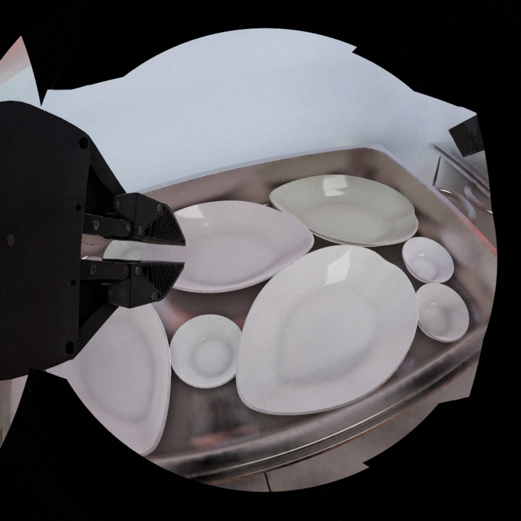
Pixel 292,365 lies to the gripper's right.
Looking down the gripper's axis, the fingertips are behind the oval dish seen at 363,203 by 193 millimeters.
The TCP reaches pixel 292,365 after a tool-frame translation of 94 millimeters to the right, 99 millimeters down and 41 millimeters forward.
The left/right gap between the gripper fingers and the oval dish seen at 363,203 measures 198 millimeters to the right.
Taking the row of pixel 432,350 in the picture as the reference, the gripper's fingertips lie above it.
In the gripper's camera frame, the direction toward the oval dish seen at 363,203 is up.
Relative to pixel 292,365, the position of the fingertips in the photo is higher.
